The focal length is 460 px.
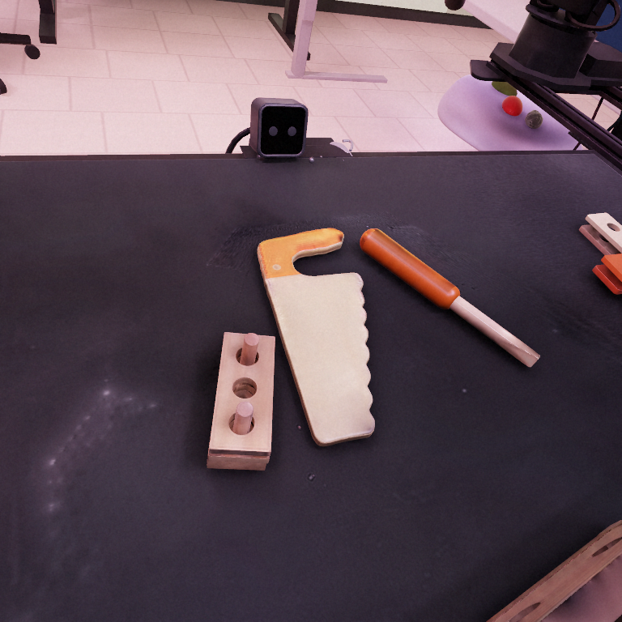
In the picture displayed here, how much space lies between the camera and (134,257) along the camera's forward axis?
0.32 meters

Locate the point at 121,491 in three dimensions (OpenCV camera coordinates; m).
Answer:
(-0.089, 0.085, 0.218)

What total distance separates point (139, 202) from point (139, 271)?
7.7cm

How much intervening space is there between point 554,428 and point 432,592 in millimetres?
135

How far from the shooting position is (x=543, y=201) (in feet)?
1.58

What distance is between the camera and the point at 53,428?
232mm

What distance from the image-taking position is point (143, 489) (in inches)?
8.68

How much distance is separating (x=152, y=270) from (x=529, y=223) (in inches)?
13.73

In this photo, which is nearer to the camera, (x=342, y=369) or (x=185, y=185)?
(x=342, y=369)

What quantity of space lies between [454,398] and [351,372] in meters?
0.07

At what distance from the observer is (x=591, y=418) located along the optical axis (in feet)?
0.98

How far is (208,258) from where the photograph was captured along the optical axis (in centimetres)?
33.3

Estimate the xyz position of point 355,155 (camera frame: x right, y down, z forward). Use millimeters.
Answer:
(46, -159, 475)

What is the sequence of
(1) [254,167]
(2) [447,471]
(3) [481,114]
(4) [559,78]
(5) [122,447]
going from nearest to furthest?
(5) [122,447] → (2) [447,471] → (1) [254,167] → (4) [559,78] → (3) [481,114]

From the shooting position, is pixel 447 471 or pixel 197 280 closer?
pixel 447 471

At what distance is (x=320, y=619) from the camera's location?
19.8cm

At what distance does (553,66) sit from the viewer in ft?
2.21
